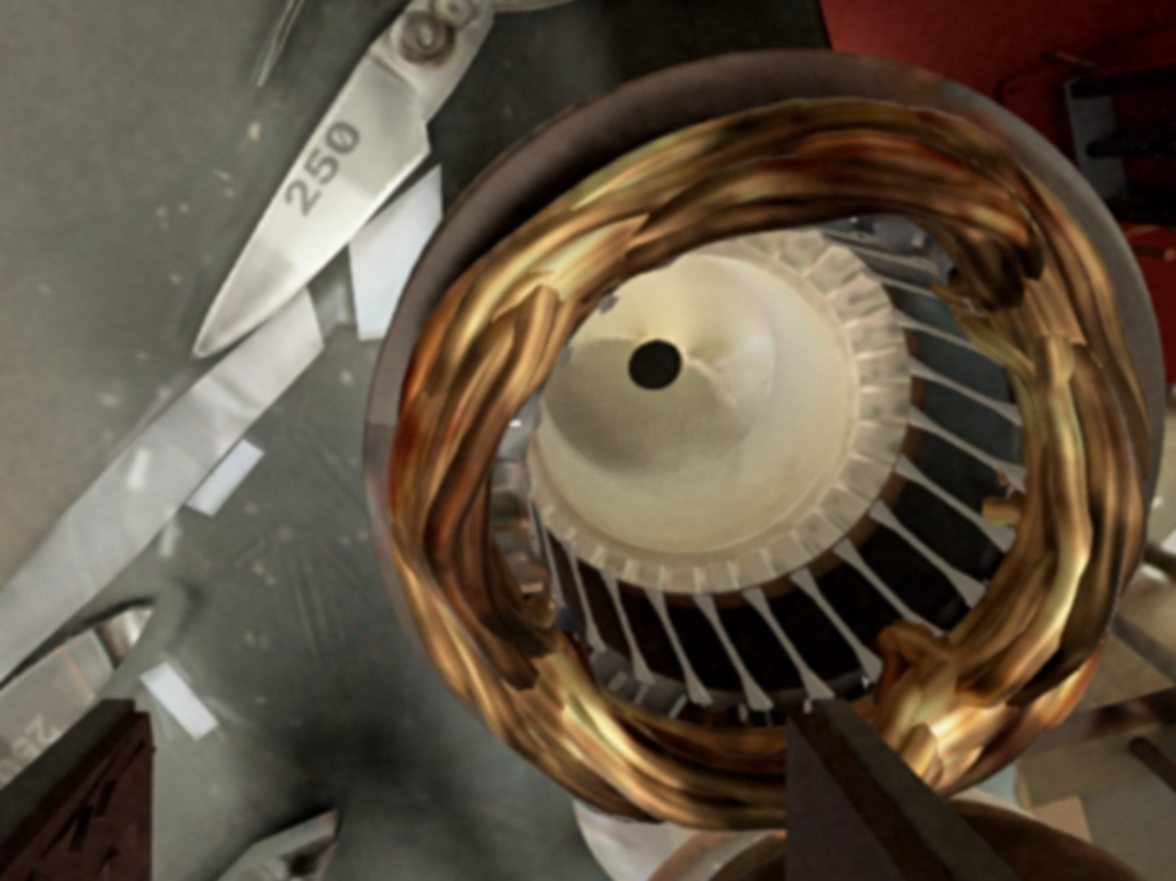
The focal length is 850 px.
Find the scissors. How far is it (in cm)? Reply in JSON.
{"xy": [15, 711], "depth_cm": 29.7}
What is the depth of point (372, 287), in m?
0.28
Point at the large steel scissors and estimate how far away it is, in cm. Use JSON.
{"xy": [368, 165], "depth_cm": 26.1}
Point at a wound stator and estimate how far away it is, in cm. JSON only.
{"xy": [466, 559], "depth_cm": 11.8}
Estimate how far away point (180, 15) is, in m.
0.26
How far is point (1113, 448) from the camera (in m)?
0.12
